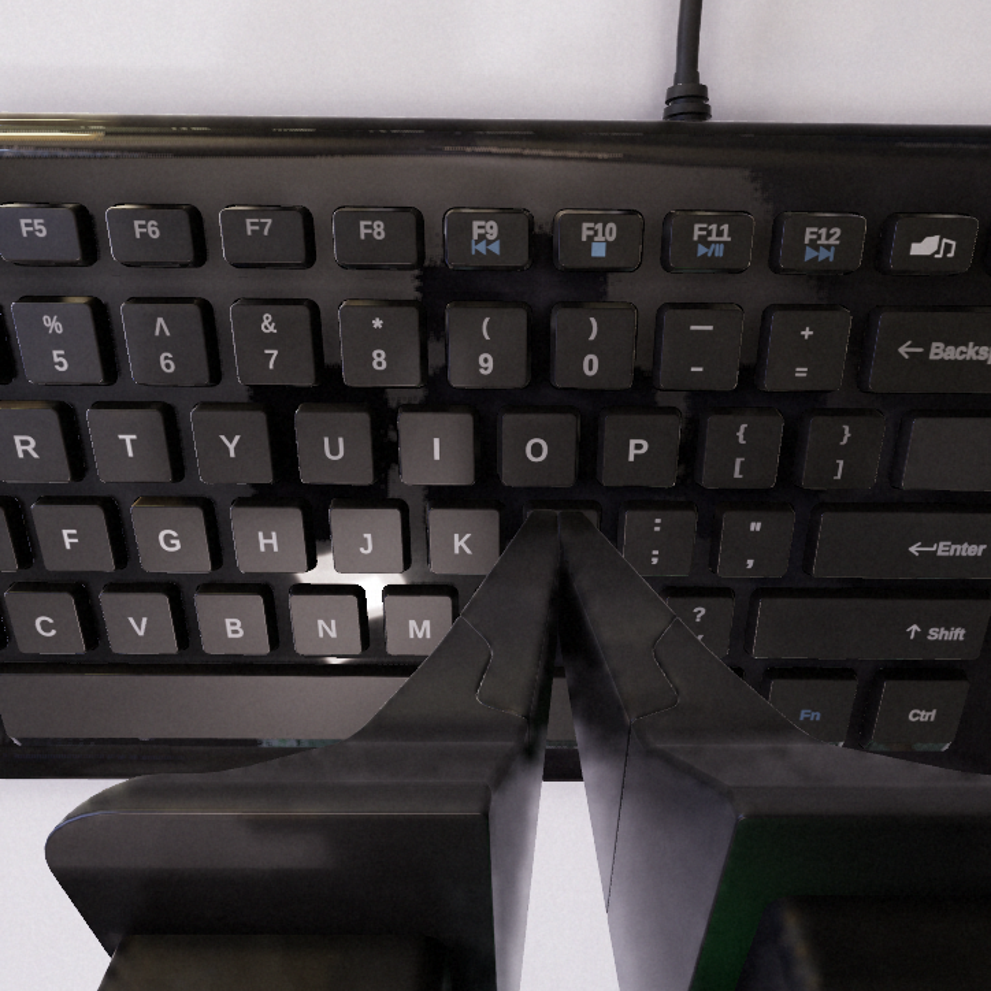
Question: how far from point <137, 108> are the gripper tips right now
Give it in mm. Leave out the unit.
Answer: 117

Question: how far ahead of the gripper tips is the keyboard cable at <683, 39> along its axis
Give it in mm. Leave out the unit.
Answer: 47

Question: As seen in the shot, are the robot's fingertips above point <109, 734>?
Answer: yes

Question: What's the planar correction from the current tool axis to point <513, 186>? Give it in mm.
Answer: 7 left / 52 up

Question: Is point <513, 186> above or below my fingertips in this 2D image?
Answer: above

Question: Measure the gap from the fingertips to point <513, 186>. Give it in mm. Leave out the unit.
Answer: 60

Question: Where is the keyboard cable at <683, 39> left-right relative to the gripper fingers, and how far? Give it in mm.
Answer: 23 right

